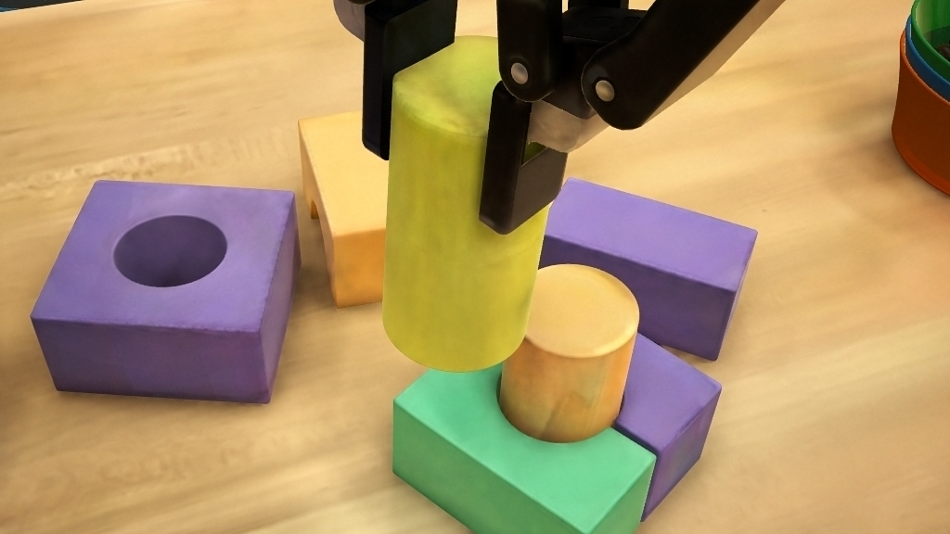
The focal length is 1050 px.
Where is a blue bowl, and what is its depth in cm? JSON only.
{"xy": [930, 79], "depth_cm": 45.4}
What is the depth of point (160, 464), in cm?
35.4
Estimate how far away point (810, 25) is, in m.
0.59
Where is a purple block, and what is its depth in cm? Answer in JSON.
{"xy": [155, 308], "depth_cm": 35.3}
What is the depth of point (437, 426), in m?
0.32
